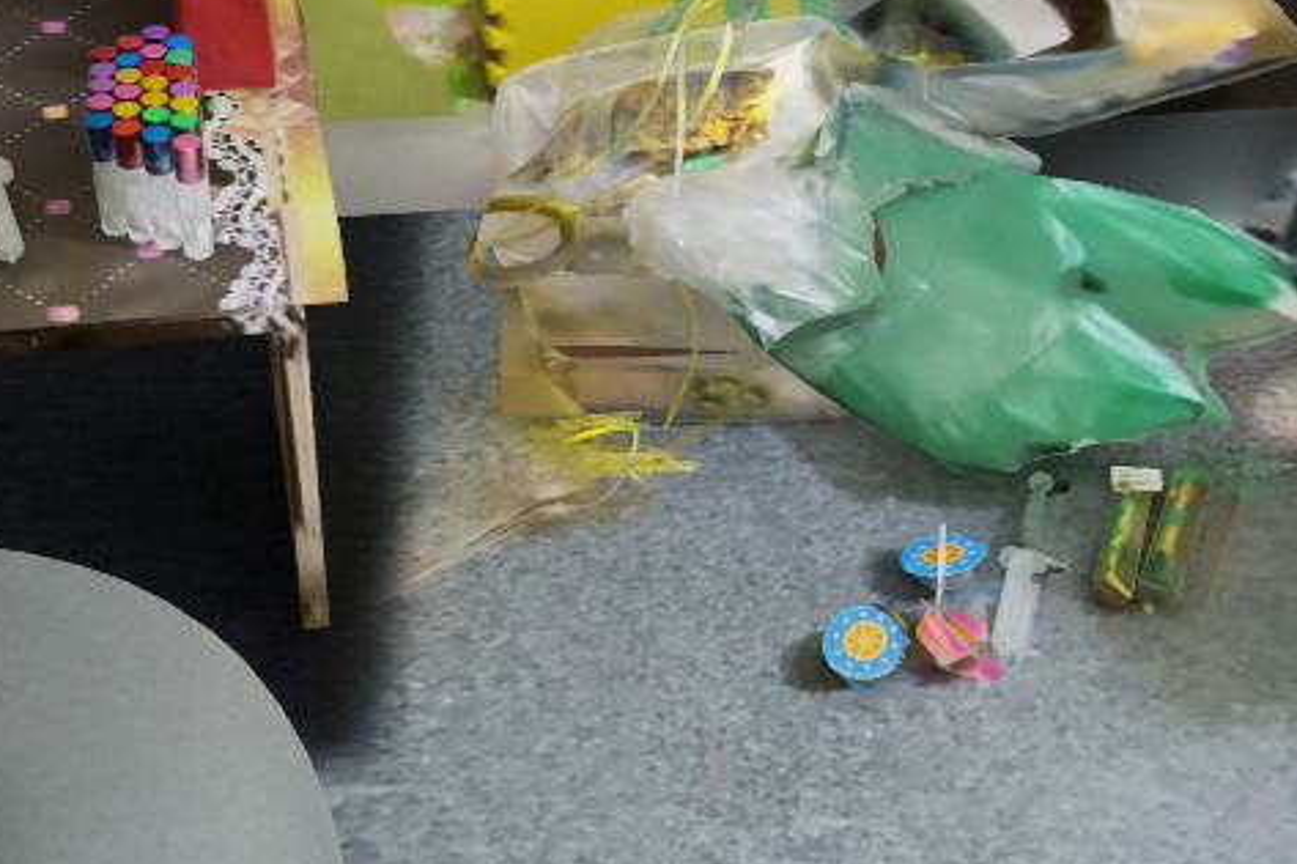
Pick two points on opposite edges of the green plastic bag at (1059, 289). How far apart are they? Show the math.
True size: about 19.4 cm
Opposite edges: (1024, 465), (1081, 181)
Size in the image = sqrt((1081 - 1024)^2 + (465 - 181)^2) = 290 px
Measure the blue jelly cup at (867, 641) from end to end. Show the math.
True size: about 5.3 cm
Opposite edges: (823, 641), (906, 641)
Size in the image = 906 - 823 = 83 px
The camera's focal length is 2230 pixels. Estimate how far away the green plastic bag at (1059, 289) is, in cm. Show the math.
Distance = focal length * true size / size in the image = 2230 * 19.4 / 290 = 149.2 cm
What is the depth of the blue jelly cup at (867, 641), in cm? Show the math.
Distance = focal length * true size / size in the image = 2230 * 5.3 / 83 = 142.4 cm
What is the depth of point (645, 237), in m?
1.407
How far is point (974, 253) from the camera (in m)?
1.491
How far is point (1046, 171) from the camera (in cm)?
157.4
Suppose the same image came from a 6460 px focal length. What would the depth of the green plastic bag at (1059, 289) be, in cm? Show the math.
Distance = focal length * true size / size in the image = 6460 * 19.4 / 290 = 432.2 cm
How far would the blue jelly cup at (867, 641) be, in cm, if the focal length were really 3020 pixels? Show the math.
Distance = focal length * true size / size in the image = 3020 * 5.3 / 83 = 192.8 cm
